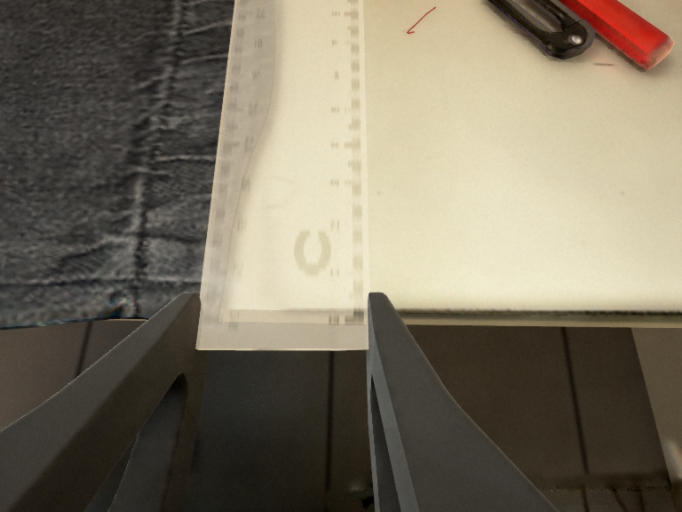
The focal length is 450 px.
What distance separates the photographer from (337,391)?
0.83 metres

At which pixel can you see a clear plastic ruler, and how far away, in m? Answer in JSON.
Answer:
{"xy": [305, 157], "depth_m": 0.100}

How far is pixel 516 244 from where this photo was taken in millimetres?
147

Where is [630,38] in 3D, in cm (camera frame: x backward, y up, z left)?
(-17.1, 8.3, -11.0)

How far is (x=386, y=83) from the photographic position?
16.9 centimetres

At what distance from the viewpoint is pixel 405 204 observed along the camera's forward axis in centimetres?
15.0

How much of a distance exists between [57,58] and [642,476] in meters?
1.02

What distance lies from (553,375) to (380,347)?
36.29 inches

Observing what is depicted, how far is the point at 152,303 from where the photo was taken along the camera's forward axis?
12.9cm

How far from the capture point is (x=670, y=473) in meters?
0.81

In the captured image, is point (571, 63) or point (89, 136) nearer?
point (89, 136)

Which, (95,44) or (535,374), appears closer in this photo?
(95,44)

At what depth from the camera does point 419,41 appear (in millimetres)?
177

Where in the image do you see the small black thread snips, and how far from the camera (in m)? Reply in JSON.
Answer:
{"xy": [571, 23], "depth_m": 0.177}

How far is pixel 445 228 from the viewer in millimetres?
148

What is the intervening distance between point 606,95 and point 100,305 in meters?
0.19

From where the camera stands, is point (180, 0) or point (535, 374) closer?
point (180, 0)

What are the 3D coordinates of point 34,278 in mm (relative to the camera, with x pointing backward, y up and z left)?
(-130, -7, 89)

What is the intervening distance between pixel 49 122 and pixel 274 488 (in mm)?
762
